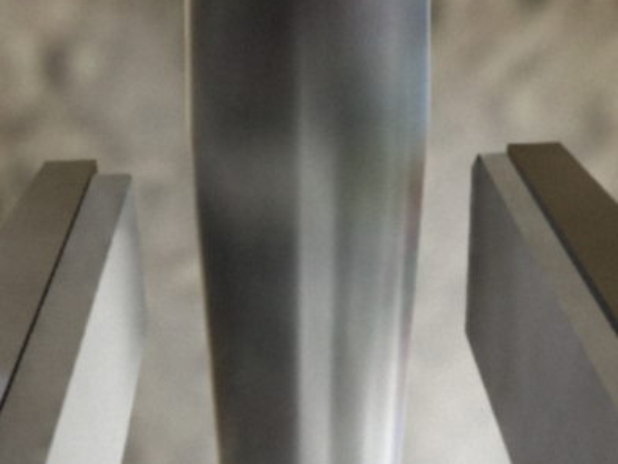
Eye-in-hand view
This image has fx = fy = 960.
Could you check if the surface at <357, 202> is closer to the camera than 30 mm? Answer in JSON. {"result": false}
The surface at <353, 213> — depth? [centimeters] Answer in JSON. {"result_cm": 6.4}
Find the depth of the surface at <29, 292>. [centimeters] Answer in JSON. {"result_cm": 5.7}
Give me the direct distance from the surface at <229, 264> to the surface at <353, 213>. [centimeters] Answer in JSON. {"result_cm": 1.0}
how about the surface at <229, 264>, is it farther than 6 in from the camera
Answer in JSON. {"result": false}
